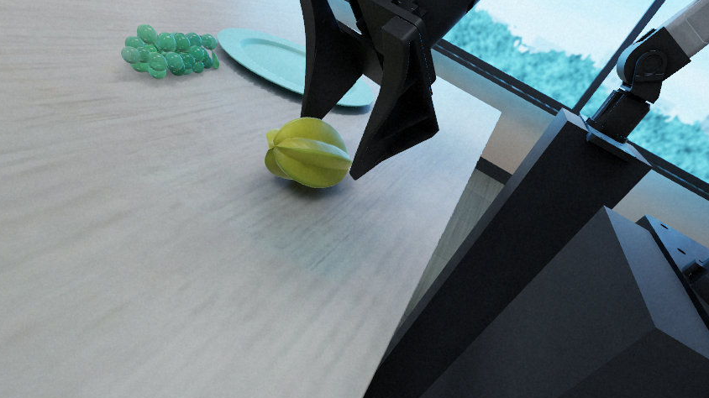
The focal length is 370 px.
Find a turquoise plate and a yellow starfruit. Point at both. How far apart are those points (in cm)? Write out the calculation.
Turquoise plate: at (289, 60), depth ≈ 59.3 cm
Yellow starfruit: at (324, 150), depth ≈ 30.0 cm
Offset in the image plane ≈ 23.2 cm
Depth offset = 59.3 - 30.0 = 29.3 cm
Total distance = sqrt(offset in the image plane^2 + depth offset^2) = sqrt(23.2^2 + 29.3^2) = 37.4 cm
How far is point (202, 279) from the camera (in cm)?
22.2
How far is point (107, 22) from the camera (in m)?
0.445
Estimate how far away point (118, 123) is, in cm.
30.4
